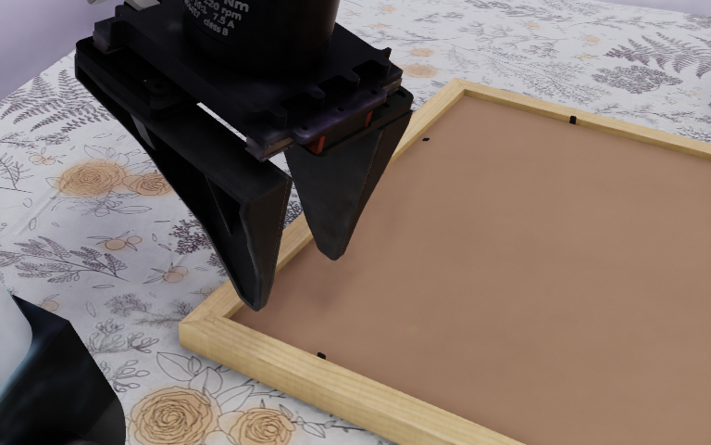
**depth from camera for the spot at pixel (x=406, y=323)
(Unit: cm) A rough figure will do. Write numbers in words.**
Forty-three centimetres.

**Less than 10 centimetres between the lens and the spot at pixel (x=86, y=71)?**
No.

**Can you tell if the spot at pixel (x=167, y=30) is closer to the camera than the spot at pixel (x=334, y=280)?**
Yes.

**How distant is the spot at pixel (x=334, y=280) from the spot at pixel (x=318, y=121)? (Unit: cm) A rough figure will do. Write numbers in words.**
Sixteen centimetres.

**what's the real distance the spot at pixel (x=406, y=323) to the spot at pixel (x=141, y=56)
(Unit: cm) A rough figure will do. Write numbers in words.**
Nineteen centimetres.

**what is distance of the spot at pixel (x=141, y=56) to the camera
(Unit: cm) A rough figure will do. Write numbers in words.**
Thirty-two centimetres.

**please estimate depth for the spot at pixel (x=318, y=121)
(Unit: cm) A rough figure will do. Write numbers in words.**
Thirty-one centimetres.

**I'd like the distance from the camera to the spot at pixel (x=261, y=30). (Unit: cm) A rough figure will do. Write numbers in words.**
Thirty centimetres.

